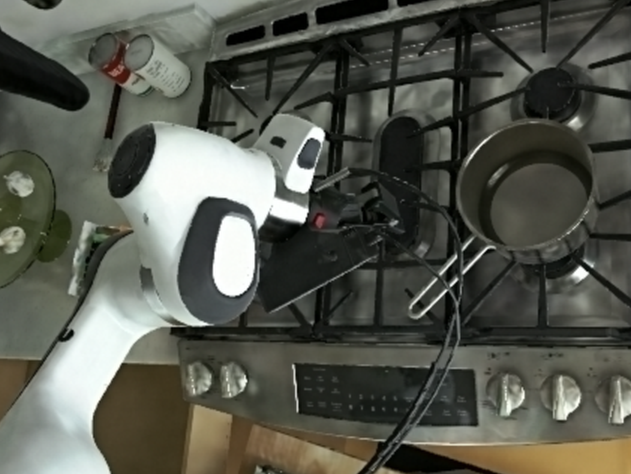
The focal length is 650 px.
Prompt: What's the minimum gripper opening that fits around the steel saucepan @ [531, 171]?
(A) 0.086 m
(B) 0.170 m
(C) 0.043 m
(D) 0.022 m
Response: (B) 0.170 m

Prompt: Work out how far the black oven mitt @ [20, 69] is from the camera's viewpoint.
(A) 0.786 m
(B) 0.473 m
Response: (A) 0.786 m

